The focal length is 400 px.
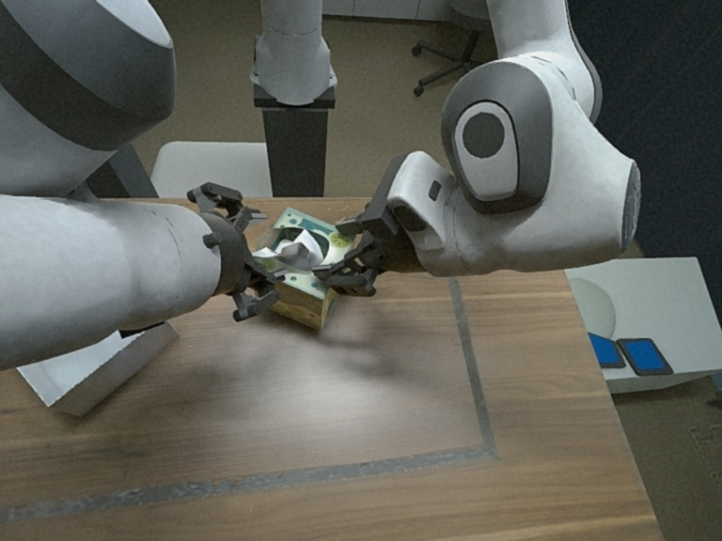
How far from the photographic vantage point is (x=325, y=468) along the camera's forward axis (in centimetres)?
53.9

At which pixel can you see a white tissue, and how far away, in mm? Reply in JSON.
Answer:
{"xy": [307, 241], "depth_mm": 508}

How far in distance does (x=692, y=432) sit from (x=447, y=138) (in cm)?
183.9

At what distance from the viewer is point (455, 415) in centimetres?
59.2

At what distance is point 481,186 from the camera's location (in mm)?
309

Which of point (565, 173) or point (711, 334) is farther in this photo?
point (711, 334)

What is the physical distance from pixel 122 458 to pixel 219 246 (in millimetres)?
383

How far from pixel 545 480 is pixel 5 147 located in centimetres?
67.1

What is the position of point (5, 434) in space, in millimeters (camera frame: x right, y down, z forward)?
(-459, 211, 515)

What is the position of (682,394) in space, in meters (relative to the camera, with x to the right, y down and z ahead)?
(1.275, 0.491, 1.588)

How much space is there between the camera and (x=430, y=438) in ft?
1.880

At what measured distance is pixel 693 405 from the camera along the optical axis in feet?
5.154

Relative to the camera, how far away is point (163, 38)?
0.205 meters

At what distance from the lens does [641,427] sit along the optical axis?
150.4 cm

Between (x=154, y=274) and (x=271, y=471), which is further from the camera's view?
(x=271, y=471)

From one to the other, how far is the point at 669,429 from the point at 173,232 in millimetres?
1904

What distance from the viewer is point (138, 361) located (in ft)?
1.819
